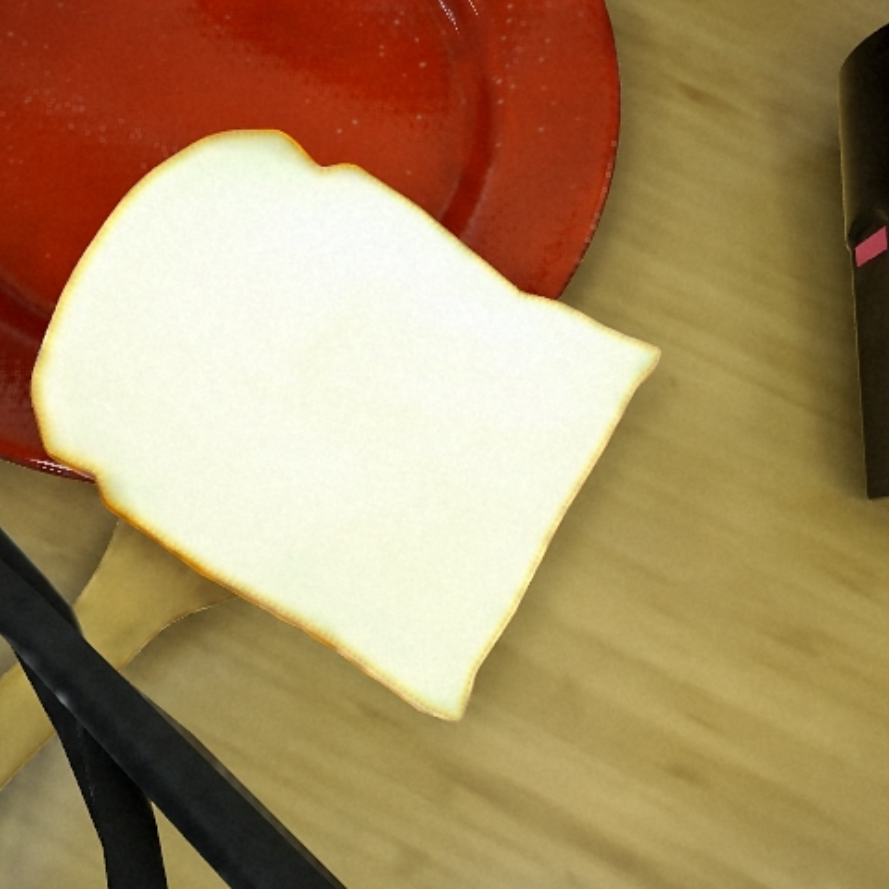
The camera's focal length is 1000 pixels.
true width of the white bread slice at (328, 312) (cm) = 13
